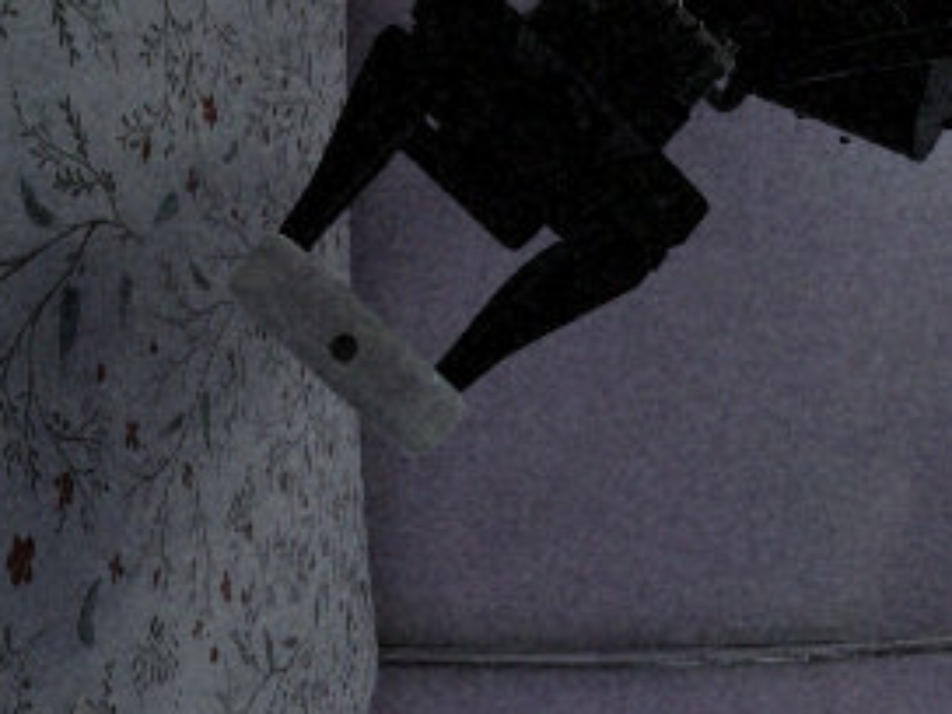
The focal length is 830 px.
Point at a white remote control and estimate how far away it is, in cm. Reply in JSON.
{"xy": [288, 292], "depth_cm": 14.6}
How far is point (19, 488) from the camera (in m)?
0.227
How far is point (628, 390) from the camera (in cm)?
84.2
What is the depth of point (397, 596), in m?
0.929
